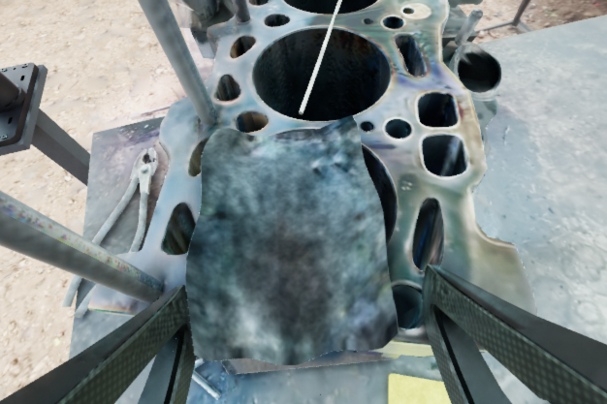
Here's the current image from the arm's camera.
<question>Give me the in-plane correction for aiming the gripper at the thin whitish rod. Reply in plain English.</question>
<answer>To center the thin whitish rod on the tool axis, the gripper moves 18 mm right and 75 mm up.</answer>
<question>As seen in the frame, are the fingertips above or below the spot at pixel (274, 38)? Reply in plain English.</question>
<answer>In the frame, the fingertips are below the spot at pixel (274, 38).</answer>
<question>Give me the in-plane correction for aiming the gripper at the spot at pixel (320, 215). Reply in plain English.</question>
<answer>To center the spot at pixel (320, 215) on the tool axis, the gripper moves 7 mm right and 13 mm up.</answer>
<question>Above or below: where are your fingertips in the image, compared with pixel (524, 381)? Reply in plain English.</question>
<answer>The fingertips appear above pixel (524, 381) in the image.</answer>
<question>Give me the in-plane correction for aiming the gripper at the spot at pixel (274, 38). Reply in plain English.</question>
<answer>To center the spot at pixel (274, 38) on the tool axis, the gripper moves 12 mm left and 76 mm up.</answer>
